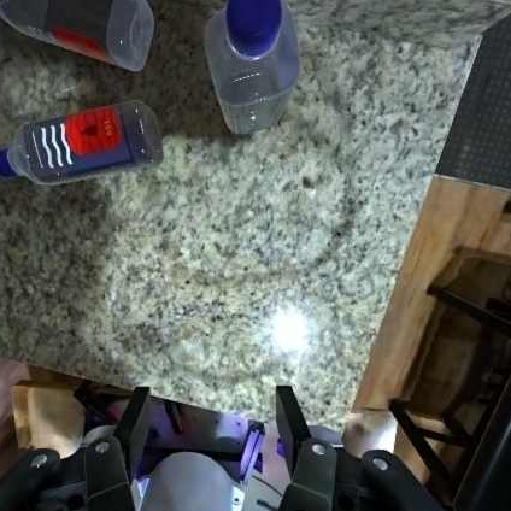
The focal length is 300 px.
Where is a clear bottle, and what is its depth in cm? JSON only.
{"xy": [269, 88], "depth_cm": 20.2}
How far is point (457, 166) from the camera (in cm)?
110.2
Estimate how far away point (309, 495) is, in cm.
8.3
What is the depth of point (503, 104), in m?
1.050
